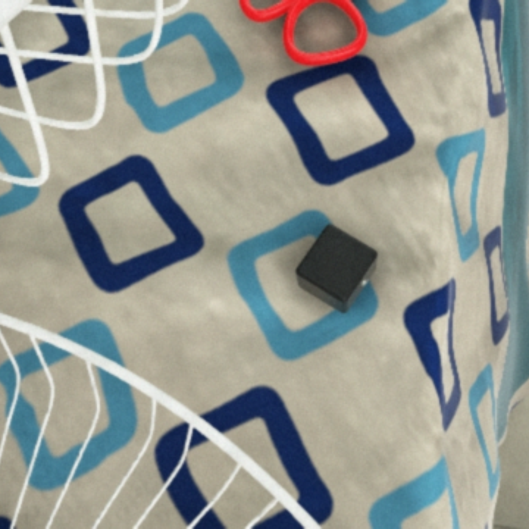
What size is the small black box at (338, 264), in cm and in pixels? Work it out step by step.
Real size ~ 2.5 cm
Endpoints: (316, 298), (356, 238)
Size in pixels = sqrt((356 - 316)**2 + (298 - 238)**2) = 72 px
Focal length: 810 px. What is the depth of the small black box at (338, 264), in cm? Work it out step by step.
Distance = focal length * real size / size in pixels = 810 * 2.5 / 72 = 28.1 cm
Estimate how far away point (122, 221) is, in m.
0.30
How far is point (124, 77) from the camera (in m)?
0.32
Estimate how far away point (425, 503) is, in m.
0.27
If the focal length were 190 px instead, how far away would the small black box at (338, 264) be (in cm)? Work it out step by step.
Distance = focal length * real size / size in pixels = 190 * 2.5 / 72 = 6.6 cm
